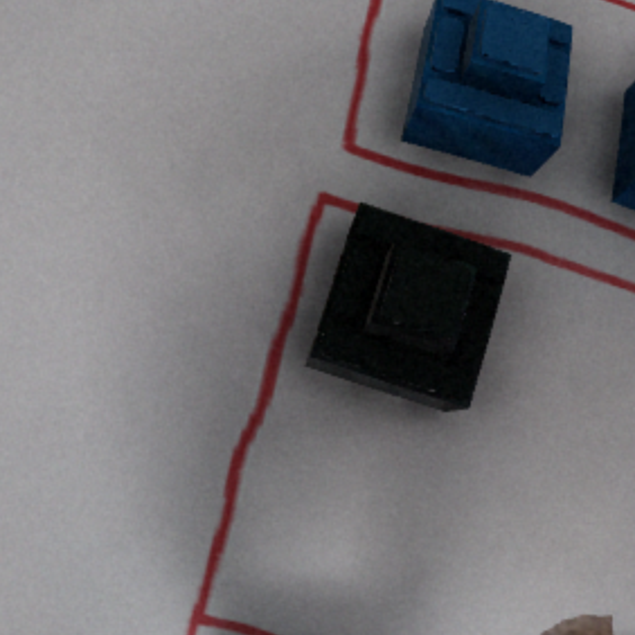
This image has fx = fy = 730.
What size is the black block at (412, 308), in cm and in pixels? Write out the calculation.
Actual span ≈ 3.3 cm
Edges: (385, 391), (438, 230)
Span in pixels = sqrt((438 - 385)^2 + (391 - 230)^2) = 169 px
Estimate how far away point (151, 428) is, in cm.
15.3
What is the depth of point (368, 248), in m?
0.14
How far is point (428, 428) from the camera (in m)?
0.15
